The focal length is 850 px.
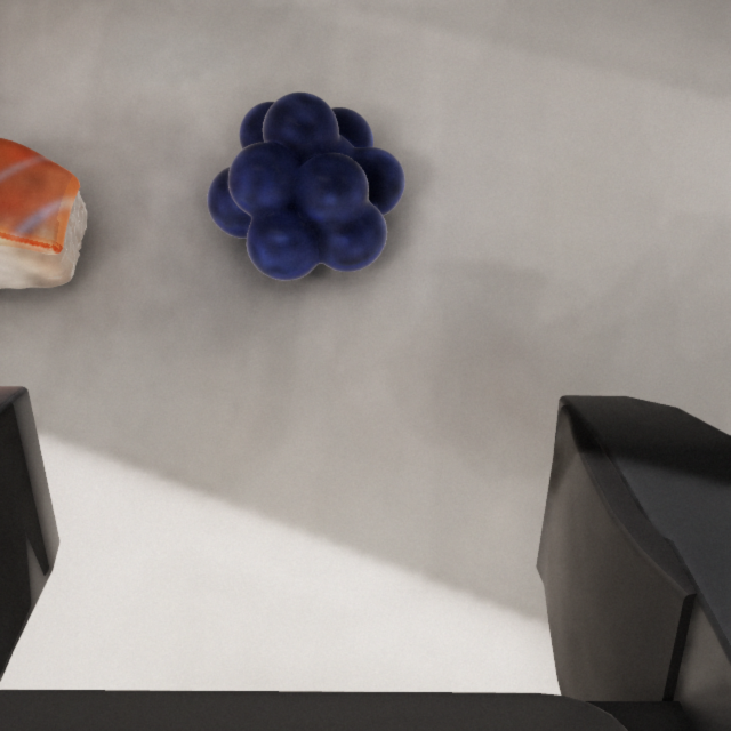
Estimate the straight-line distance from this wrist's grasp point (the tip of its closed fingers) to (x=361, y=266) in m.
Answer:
0.111

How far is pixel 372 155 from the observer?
0.661 ft

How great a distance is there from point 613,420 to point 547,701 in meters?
0.059

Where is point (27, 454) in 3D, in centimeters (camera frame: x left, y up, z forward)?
(3.3, -0.9, 8.4)

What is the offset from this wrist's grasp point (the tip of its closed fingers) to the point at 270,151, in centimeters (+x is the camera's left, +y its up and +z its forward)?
(1.4, 5.7, 9.8)

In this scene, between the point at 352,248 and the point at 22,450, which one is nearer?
the point at 22,450

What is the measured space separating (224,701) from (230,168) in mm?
183

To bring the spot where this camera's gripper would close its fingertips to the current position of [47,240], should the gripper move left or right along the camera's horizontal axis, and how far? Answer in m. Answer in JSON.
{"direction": "left", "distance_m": 0.064}

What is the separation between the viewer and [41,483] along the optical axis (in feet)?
0.290

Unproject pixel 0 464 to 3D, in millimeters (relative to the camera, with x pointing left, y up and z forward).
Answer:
(33, -9, 77)

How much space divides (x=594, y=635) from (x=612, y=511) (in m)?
0.012

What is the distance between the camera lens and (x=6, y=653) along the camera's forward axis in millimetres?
79

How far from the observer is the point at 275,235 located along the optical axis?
0.190 meters

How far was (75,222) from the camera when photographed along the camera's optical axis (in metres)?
0.202

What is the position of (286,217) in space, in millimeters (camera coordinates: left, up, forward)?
(18, 33, 191)

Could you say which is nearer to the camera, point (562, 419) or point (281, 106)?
point (562, 419)

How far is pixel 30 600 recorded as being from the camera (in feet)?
0.277

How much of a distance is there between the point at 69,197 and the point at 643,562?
0.175m

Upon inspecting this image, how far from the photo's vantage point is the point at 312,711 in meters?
0.019

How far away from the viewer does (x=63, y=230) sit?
194 mm

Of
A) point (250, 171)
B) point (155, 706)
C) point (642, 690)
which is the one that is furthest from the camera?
point (250, 171)

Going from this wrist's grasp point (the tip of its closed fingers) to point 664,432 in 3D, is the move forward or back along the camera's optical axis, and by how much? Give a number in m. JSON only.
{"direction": "back", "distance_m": 0.019}

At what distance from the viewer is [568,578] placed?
74 mm

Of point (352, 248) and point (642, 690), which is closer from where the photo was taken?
point (642, 690)

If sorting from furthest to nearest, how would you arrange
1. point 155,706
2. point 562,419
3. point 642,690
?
point 562,419 > point 642,690 > point 155,706
